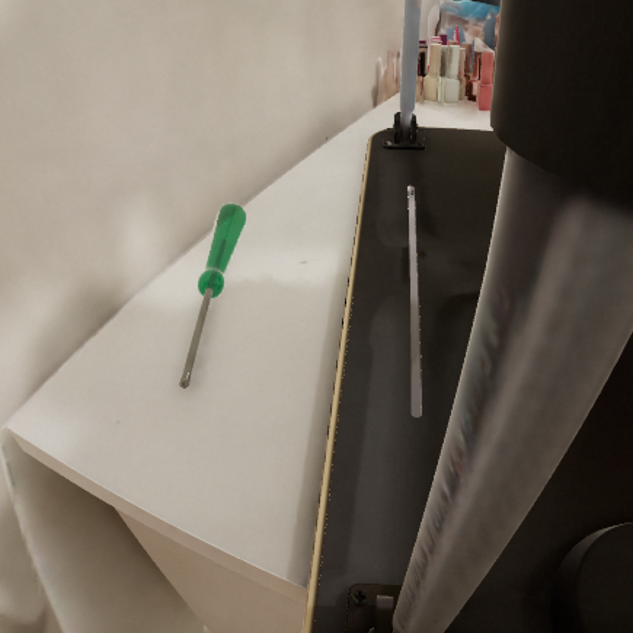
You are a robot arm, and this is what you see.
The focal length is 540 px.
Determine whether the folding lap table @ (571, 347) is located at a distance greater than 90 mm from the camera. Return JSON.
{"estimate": false}
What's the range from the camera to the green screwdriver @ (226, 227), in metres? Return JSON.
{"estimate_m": 0.392}
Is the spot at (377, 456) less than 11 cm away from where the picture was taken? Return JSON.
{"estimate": false}
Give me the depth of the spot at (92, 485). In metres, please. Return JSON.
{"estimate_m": 0.255}
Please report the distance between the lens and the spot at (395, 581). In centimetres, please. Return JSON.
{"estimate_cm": 19.0}
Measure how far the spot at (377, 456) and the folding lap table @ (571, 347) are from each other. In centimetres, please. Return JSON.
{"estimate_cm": 20.5}
